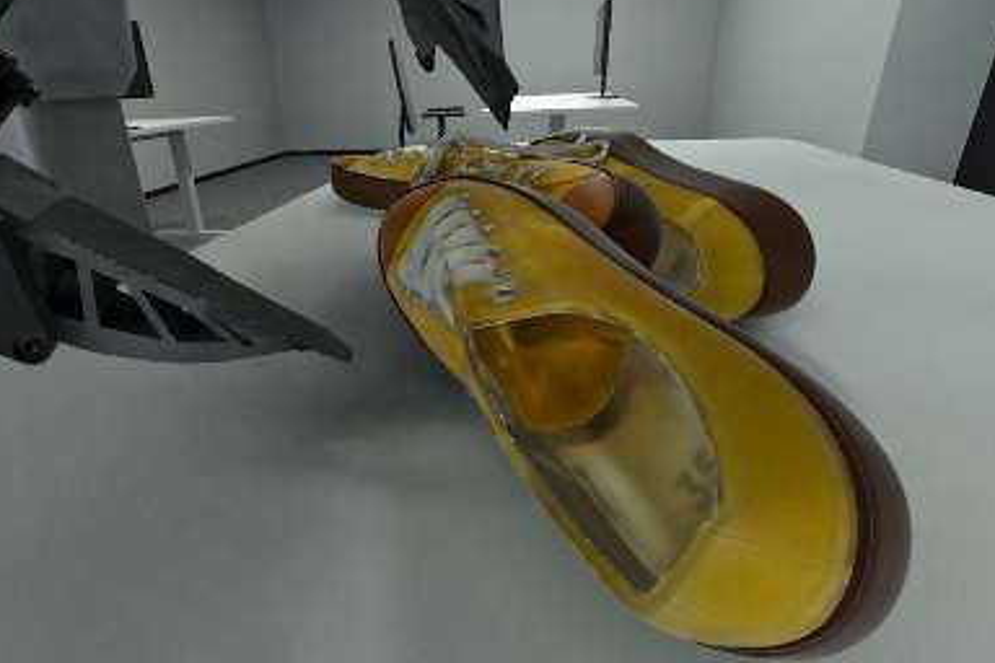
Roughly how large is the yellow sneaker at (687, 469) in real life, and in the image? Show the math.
Physical size ≈ 20.6 cm
Edge pixels: (378, 237), (885, 617)
Size in the image = √((885 - 378)² + (617 - 237)²) = 634 px
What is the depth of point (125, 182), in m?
0.439
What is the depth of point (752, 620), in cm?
8.1
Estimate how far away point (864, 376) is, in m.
0.221
